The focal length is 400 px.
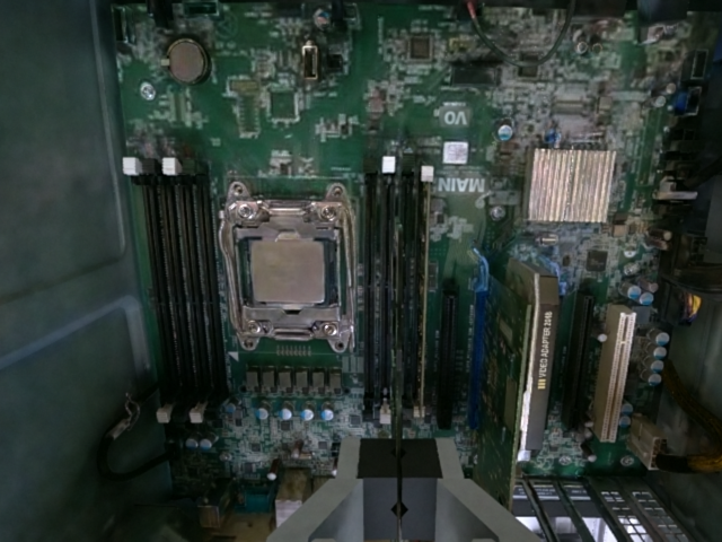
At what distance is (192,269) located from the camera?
243mm

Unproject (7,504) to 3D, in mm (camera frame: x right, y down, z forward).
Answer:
(-142, 94, 171)

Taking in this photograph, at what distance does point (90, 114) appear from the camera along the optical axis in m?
0.214

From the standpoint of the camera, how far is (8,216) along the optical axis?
16.7 cm

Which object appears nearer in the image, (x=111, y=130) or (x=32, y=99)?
(x=32, y=99)

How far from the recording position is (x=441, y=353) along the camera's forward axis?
244 millimetres

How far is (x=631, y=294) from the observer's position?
22.8cm

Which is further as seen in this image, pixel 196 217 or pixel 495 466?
pixel 196 217

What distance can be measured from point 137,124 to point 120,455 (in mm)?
188

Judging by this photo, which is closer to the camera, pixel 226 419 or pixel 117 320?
pixel 117 320

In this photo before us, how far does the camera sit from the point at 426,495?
0.094 meters

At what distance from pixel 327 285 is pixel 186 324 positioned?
9.2 centimetres

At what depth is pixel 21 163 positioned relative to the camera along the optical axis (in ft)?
0.569

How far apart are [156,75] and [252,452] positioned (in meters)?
0.237

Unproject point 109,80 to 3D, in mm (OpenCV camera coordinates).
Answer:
(-134, -102, 224)

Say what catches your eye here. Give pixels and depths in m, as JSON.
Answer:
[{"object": "silver processor", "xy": [288, 267], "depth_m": 0.238}, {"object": "graphics card", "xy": [531, 308], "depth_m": 0.174}, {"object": "green ram module", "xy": [421, 330], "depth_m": 0.225}]

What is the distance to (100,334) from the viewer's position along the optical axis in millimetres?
227

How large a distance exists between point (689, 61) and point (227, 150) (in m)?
0.253
